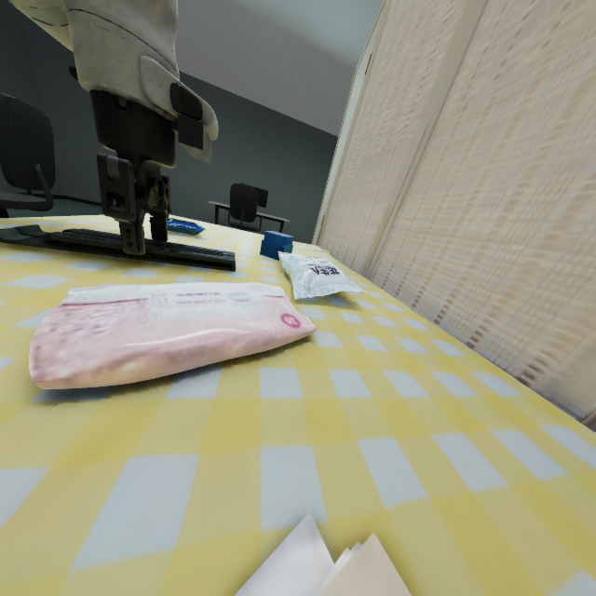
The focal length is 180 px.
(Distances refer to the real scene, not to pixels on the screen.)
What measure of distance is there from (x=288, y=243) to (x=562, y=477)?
0.46m

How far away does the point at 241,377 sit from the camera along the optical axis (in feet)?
0.41

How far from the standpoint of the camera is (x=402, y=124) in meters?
0.54

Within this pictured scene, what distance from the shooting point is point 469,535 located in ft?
0.26

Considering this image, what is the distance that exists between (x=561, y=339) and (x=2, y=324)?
0.47m

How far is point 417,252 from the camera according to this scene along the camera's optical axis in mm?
405

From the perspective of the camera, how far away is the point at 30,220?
314mm

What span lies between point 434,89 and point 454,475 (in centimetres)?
73.6

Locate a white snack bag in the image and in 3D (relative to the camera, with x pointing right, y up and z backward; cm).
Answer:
[301,271], at (0.5, 4.3, -29.7)

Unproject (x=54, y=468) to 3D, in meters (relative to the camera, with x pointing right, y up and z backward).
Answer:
(-0.093, -0.065, -0.070)

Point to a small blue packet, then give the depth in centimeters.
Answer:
[186,225], 46.1 centimeters

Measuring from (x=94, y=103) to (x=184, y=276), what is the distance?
0.624ft

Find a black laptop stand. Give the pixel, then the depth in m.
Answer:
[163, 252], 0.263 m

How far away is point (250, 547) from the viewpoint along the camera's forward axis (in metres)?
0.06

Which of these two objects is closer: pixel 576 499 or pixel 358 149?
pixel 576 499

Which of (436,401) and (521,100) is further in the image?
(521,100)

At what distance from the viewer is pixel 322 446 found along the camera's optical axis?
0.321 feet

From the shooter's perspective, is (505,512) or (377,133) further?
(377,133)

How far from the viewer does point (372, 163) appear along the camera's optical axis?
65.1cm

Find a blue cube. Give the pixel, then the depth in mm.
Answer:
(269, 246), 447 mm

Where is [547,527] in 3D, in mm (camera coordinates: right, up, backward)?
(120, -110, -88)
